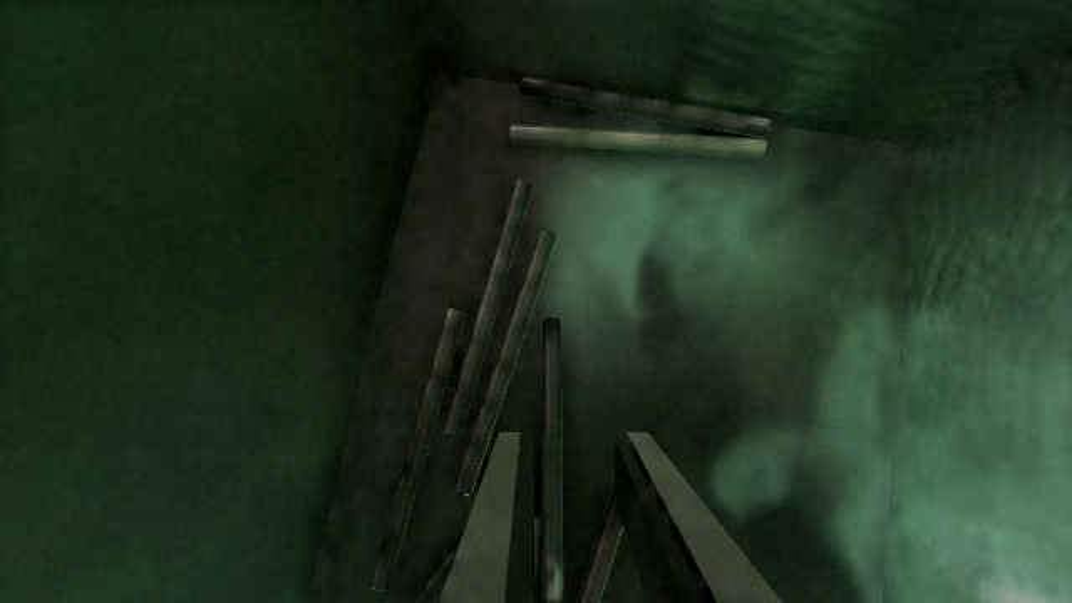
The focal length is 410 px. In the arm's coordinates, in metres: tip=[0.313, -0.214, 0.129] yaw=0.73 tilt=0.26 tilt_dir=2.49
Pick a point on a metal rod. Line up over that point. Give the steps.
Metal rod: pixel (556, 494)
Going straight down, the gripper lands at: (567, 427)
Error right in the image ≈ -0.003 m
Error up in the image ≈ -0.019 m
Image right, in the arm's axes = (cos(yaw), sin(yaw)) = (cos(0.73), sin(0.73)) = (0.745, 0.667)
Image up, in the arm's axes = (-sin(yaw), cos(yaw)) = (-0.667, 0.745)
Move = error right · image right + error up · image up = -0.003 · (0.745, 0.667) + (-0.019) · (-0.667, 0.745) = (0.010, -0.016) m
Target = tip + move = (0.313, -0.214) + (0.010, -0.016) = (0.323, -0.230) m
Distance to move = √(0.010² + (-0.016)²) = 0.019 m
Lined up before moving (within 0.02 m)? 0.019 < 0.02, so yes
